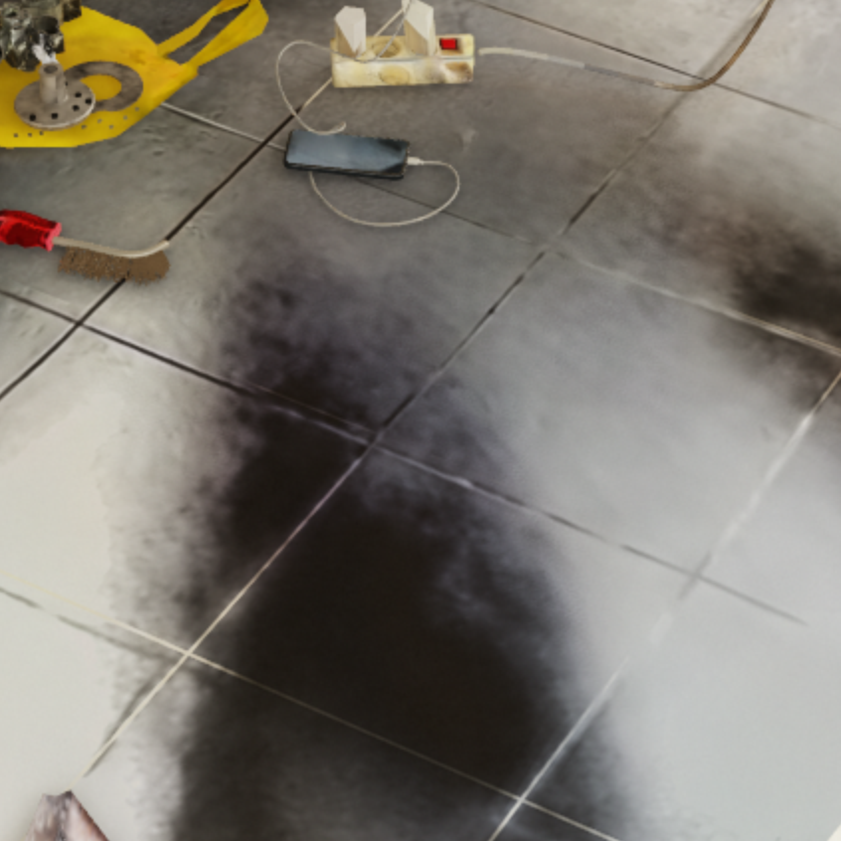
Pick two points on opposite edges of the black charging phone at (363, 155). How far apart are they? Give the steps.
Actual size ≈ 15.8 cm
Opposite edges: (286, 148), (407, 160)
Apparent size = √((407 − 286)² + (160 − 148)²) = 122 px
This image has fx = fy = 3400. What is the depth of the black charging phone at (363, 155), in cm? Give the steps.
Depth = focal length × actual size ÷ apparent size = 3400 × 15.8 ÷ 122 = 440.3 cm
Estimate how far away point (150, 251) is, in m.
4.27
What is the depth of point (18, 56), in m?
4.55
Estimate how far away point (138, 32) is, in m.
4.64
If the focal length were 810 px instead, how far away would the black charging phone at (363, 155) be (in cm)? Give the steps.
Depth = focal length × actual size ÷ apparent size = 810 × 15.8 ÷ 122 = 104.9 cm
